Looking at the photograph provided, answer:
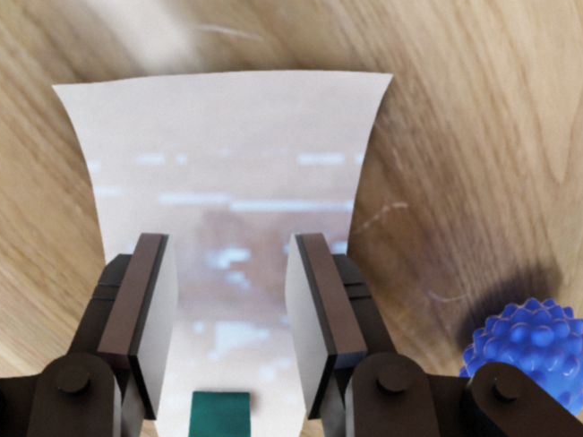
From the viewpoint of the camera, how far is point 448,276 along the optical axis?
0.462ft

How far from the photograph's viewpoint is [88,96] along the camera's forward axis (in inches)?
2.91

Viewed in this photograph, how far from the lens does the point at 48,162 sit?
96 mm

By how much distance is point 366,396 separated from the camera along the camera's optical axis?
0.162ft

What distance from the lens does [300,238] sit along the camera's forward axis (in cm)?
8.3

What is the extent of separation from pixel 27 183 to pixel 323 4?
4.06 inches

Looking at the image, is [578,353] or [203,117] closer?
[203,117]

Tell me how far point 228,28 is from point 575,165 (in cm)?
14.0

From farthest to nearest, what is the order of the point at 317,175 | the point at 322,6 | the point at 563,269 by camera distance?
the point at 563,269 → the point at 317,175 → the point at 322,6

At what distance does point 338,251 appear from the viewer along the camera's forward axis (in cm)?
12.2

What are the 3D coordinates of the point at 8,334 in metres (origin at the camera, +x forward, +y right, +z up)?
(0.134, -0.127, -0.059)

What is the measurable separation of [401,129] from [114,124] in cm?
7.9

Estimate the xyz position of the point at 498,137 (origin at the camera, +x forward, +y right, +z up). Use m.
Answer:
(0.112, 0.070, 0.024)

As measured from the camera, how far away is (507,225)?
13.2cm

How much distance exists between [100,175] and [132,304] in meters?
0.054

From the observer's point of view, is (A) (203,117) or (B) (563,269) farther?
(B) (563,269)

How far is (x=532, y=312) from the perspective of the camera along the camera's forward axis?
0.132m

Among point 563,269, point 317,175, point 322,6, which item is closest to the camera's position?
point 322,6

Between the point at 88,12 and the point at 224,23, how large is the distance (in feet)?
0.119

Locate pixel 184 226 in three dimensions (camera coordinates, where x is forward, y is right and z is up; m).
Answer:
(0.111, -0.032, -0.003)

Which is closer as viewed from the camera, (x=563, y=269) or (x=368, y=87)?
(x=368, y=87)

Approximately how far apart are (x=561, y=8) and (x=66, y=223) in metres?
0.180

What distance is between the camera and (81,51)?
8.1 centimetres
